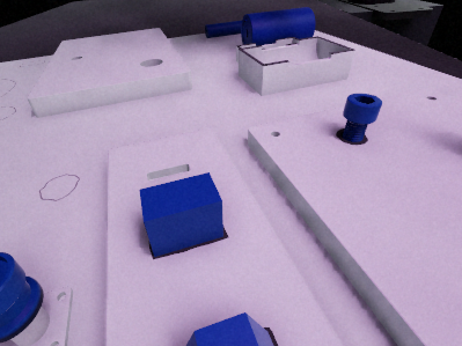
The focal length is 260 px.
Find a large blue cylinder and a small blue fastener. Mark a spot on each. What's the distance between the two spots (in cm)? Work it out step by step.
Large blue cylinder: at (270, 26), depth ≈ 22.7 cm
Small blue fastener: at (358, 108), depth ≈ 10.2 cm
Gap across the image ≈ 8.6 cm
Depth gap = 22.7 - 10.2 = 12.5 cm
Straight-line distance = sqrt(gap across the image^2 + depth gap^2) = sqrt(8.6^2 + 12.5^2) = 15.2 cm
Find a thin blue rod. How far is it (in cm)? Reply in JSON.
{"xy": [229, 28], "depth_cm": 29.3}
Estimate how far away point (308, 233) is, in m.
0.09
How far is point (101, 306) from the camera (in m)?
0.07
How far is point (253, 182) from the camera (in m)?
0.11
